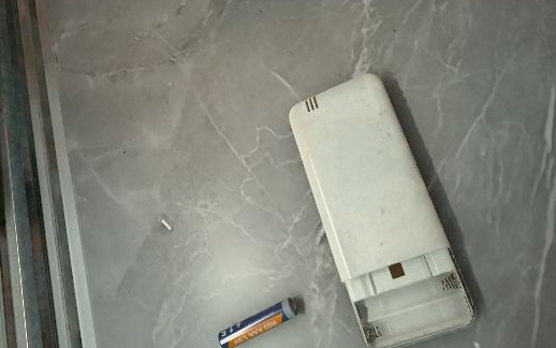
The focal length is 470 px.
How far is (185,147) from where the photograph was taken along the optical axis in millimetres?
285

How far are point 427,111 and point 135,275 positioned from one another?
0.622 ft

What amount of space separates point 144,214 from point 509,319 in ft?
0.670

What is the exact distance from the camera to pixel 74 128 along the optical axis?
0.322 m

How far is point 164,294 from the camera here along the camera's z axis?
26.8cm

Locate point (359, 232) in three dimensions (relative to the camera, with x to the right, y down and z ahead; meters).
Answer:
(0.038, 0.027, 0.219)

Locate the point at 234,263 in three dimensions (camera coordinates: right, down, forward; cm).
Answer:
(-2.4, 4.9, 25.7)

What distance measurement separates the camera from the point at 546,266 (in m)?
0.203

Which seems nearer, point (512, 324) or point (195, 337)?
point (512, 324)

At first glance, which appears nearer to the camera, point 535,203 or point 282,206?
point 535,203

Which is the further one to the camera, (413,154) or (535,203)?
(413,154)

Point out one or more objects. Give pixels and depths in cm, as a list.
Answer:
- blue orange battery (244, 329): 23.5 cm
- white remote control (386, 255): 21.2 cm

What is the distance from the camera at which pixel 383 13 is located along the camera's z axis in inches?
10.14

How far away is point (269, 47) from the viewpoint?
11.00 inches

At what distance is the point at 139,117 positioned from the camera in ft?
0.996

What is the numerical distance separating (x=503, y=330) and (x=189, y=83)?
220 mm

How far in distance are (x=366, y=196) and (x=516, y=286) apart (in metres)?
0.077

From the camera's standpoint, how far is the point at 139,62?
0.314 metres
